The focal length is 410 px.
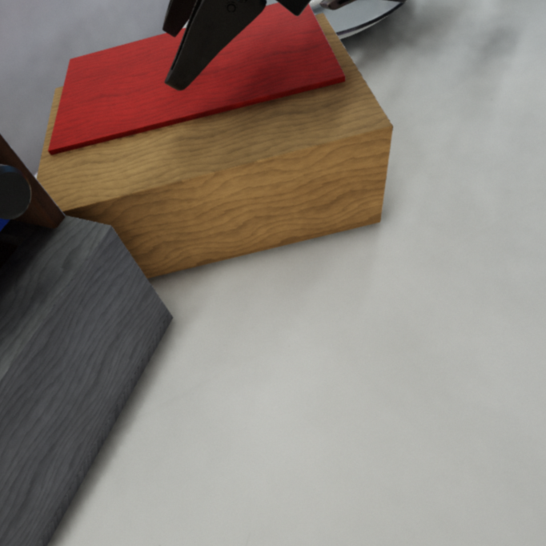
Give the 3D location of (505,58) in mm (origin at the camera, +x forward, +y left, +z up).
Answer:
(395, -208, 192)

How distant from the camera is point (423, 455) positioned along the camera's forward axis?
0.210m

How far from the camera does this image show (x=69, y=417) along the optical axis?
0.653 feet

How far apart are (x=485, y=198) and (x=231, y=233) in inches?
7.14

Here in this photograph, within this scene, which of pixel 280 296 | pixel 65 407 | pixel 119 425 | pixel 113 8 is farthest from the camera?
pixel 113 8

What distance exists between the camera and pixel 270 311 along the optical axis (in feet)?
0.889

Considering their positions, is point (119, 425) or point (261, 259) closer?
point (119, 425)

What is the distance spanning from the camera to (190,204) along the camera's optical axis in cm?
25.1

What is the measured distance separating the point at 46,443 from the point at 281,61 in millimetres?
273

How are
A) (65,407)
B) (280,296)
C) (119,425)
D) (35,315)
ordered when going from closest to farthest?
(35,315) → (65,407) → (119,425) → (280,296)

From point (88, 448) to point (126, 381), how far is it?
0.138ft

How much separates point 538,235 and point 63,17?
0.444 m

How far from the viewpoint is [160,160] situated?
9.82 inches

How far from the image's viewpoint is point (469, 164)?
0.325m

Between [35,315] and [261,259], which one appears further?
[261,259]

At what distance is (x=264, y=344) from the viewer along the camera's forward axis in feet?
0.844

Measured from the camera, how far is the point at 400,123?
0.363 metres

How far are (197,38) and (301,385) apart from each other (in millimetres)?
197

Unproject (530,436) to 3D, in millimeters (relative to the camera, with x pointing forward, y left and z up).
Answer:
(210, -128, -83)

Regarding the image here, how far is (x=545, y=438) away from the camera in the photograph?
20.9cm

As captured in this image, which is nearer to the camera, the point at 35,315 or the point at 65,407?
the point at 35,315

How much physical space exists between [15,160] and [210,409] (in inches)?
6.47

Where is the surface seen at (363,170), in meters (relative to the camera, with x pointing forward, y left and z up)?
(0.259, -0.054, 0.062)
